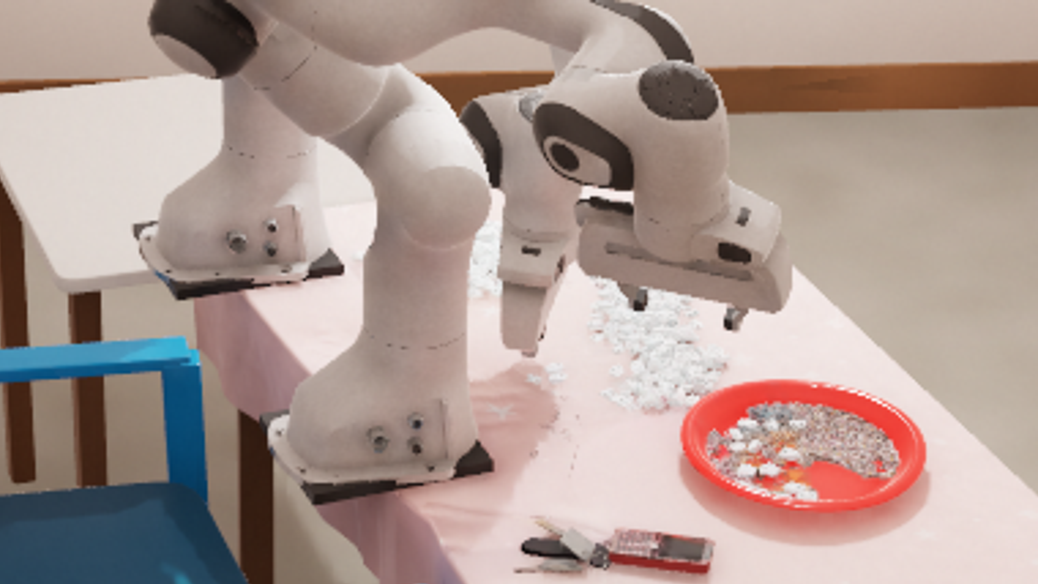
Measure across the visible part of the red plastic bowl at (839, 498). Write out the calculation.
True size ≈ 26.8 cm
Edges: (680, 433), (925, 456)
Apparent size = √((925 - 680)² + (456 - 433)²) = 246 px
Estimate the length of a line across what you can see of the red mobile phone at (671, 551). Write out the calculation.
True size ≈ 10.8 cm
Edges: (609, 544), (712, 557)
Apparent size = √((712 - 609)² + (557 - 544)²) = 104 px
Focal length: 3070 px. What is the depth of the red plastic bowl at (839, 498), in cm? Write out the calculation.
Distance from the camera = focal length · true size / apparent size = 3070 · 26.8 / 246 = 334.5 cm
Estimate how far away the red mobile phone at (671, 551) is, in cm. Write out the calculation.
Distance from the camera = focal length · true size / apparent size = 3070 · 10.8 / 104 = 318.8 cm
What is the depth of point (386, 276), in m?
3.156
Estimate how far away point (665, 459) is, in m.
3.342
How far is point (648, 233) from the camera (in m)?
2.770
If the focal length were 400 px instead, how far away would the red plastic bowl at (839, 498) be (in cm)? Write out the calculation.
Distance from the camera = focal length · true size / apparent size = 400 · 26.8 / 246 = 43.6 cm
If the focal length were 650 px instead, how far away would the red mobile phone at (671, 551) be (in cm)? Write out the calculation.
Distance from the camera = focal length · true size / apparent size = 650 · 10.8 / 104 = 67.5 cm
